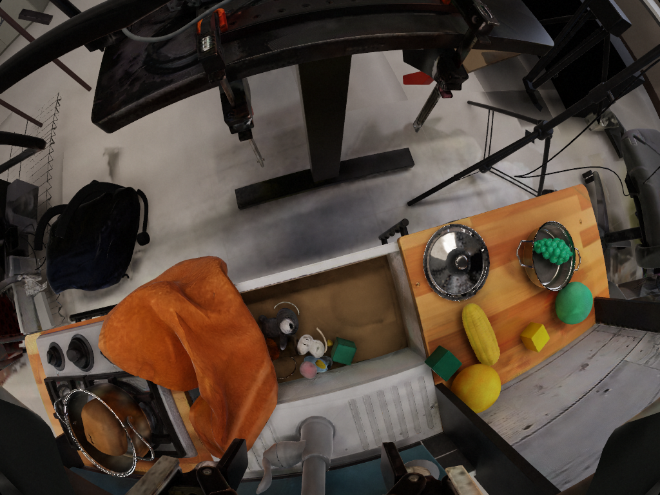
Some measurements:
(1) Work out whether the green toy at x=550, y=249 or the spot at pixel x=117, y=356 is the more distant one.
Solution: green toy at x=550, y=249
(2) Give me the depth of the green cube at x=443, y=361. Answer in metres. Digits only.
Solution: 0.296
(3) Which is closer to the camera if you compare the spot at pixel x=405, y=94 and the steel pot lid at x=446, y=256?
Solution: steel pot lid at x=446, y=256
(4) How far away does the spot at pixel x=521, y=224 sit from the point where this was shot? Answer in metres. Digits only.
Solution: 0.345
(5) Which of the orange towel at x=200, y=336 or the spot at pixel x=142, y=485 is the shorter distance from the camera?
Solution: spot at pixel x=142, y=485
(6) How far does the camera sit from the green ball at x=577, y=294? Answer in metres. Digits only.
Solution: 0.287
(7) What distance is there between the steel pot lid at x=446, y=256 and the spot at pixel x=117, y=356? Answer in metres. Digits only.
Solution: 0.439
